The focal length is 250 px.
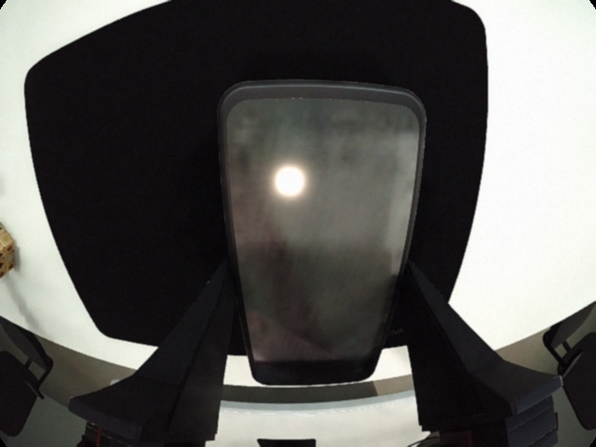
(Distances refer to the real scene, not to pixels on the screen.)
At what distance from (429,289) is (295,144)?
74 mm

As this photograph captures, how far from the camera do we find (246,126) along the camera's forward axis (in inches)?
3.11

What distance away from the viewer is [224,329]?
90 millimetres

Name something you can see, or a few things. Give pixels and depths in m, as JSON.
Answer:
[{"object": "phone", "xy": [351, 159], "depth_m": 0.084}]

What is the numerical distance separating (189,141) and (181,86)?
1.33 inches

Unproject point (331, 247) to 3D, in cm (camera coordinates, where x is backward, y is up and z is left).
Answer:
(-9.7, -0.9, -1.3)

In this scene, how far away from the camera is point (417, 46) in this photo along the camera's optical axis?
0.110 meters

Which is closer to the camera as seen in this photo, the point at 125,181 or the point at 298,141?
the point at 298,141

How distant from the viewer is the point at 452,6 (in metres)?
0.095

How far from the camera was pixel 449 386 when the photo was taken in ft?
0.207

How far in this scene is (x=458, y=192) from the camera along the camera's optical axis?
5.83 inches

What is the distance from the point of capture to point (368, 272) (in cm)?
10.2

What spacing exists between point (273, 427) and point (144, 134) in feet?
1.418

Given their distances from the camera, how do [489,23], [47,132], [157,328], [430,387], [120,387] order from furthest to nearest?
[157,328] → [47,132] → [489,23] → [430,387] → [120,387]

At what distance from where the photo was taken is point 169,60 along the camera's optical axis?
113mm

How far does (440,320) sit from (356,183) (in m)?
0.058

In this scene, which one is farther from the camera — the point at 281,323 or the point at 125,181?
the point at 125,181

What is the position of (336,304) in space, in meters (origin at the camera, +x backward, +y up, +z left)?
(-0.108, -0.036, -0.017)
